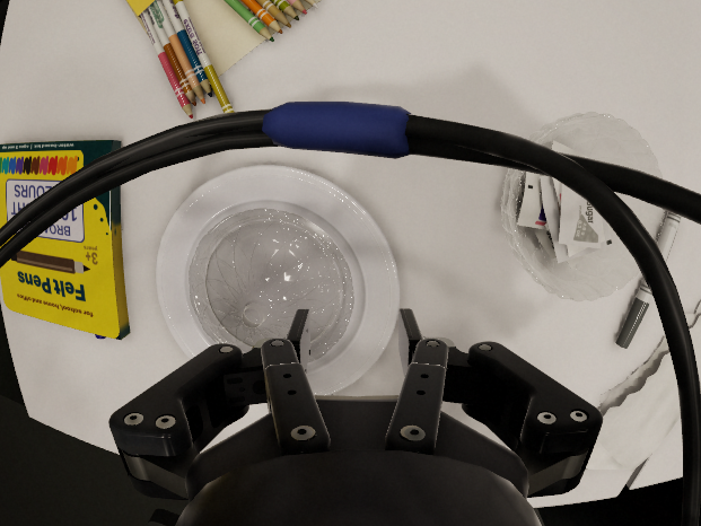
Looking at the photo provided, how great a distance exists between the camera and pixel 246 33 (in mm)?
242

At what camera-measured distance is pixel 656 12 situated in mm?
217

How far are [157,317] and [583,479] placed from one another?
1.564ft

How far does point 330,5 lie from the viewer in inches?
9.32

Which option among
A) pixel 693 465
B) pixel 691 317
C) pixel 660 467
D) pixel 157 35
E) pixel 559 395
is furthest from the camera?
pixel 660 467

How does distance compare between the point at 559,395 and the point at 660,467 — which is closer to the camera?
the point at 559,395

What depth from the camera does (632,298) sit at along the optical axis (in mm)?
289

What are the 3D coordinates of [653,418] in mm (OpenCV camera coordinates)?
(331, 174, 323)

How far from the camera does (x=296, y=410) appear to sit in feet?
0.313

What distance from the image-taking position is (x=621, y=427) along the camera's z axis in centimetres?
32.0

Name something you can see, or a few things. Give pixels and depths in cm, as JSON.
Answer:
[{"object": "small packet", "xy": [546, 192], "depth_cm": 24.1}]

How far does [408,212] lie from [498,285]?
9.1 cm

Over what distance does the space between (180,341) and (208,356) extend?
19.6 cm

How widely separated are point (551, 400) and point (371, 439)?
53mm

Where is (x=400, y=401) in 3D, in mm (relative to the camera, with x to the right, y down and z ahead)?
(13, 37, 100)

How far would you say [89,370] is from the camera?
331 mm

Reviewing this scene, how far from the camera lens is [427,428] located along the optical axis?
88mm

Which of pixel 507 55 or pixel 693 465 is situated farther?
pixel 507 55
